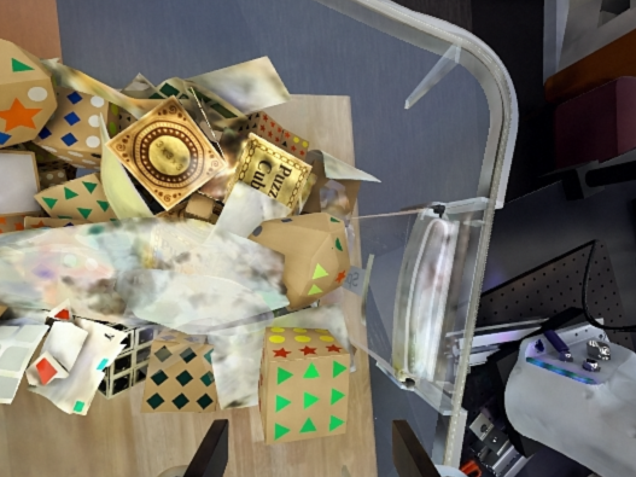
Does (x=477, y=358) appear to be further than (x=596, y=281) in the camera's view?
No

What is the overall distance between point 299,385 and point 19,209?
0.289 m

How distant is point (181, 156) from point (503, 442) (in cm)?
63.2

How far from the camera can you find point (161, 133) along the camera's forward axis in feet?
0.585

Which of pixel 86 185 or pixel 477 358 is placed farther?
pixel 477 358

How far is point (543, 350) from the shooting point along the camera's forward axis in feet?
1.379

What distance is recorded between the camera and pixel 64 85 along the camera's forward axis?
0.679 ft

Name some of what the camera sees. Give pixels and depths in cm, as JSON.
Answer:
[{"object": "whitish translucent sheet", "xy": [146, 292], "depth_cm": 18.3}, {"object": "puzzle cube", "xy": [309, 365], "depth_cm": 16.4}, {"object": "puzzle box", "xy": [145, 149], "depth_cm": 17.8}]

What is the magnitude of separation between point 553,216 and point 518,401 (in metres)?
0.358

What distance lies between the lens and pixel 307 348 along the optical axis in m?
0.176

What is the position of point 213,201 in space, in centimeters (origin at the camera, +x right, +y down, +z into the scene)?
(-8.8, -3.0, 20.7)

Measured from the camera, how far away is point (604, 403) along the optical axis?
328mm

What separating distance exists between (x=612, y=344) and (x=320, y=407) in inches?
20.28

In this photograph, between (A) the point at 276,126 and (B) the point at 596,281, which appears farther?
(B) the point at 596,281

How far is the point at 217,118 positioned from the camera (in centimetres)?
23.6

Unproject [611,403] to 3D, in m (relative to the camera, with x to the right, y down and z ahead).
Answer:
(0.349, 0.200, 0.326)

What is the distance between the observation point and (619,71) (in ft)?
3.629

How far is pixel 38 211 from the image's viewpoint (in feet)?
0.755
